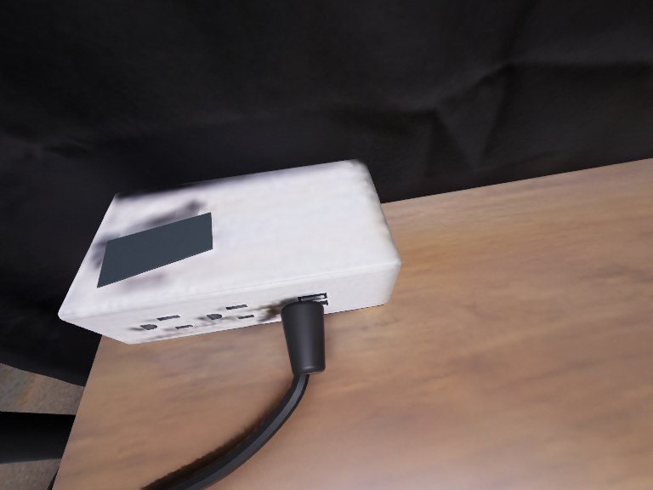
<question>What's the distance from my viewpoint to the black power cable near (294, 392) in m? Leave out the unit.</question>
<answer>0.10</answer>
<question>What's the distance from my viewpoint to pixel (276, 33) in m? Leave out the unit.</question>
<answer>0.10</answer>
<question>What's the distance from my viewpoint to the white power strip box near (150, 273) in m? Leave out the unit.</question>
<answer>0.11</answer>
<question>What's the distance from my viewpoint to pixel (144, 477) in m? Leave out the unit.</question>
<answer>0.11</answer>
